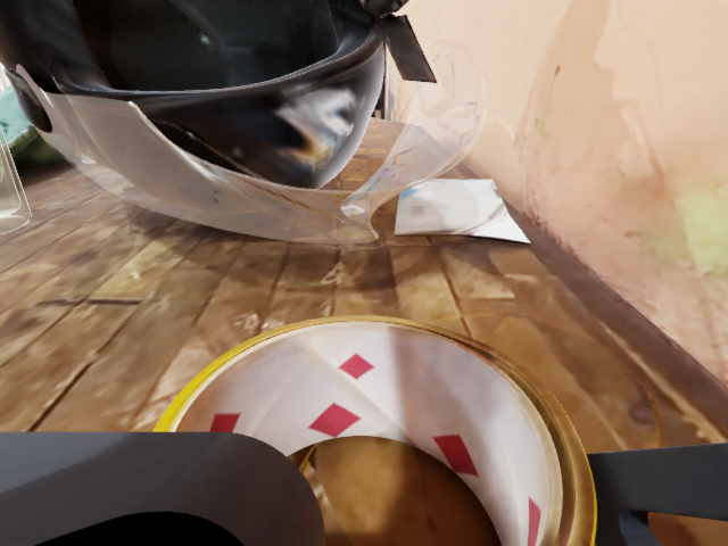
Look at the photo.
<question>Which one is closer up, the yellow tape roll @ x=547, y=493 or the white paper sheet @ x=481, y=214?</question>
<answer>the yellow tape roll</answer>
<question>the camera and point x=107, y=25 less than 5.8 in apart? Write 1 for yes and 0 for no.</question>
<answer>0</answer>
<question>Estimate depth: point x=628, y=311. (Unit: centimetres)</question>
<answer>22.2 cm</answer>
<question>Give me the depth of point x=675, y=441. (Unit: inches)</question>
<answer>5.7 in</answer>
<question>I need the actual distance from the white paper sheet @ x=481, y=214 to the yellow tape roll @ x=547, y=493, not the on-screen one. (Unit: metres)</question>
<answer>0.300 m</answer>
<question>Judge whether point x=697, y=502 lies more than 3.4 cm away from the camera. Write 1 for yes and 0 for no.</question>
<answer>1</answer>
